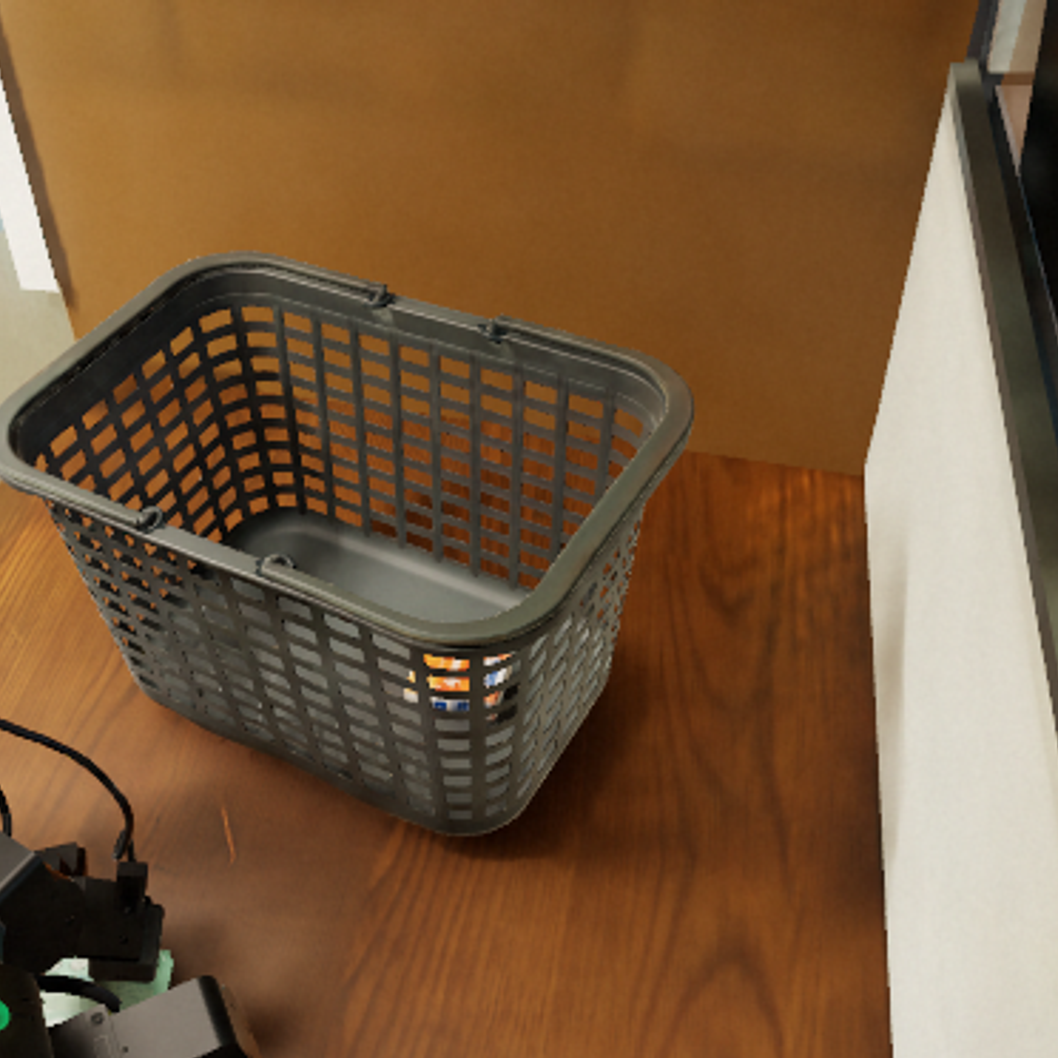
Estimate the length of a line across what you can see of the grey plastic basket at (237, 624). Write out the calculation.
True size: about 35.9 cm
Edge pixels: (232, 742), (386, 290)
Size in the image = sqrt((386 - 232)^2 + (742 - 290)^2) = 478 px
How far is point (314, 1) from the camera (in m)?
1.11
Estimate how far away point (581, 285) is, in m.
1.21
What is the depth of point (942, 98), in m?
1.00
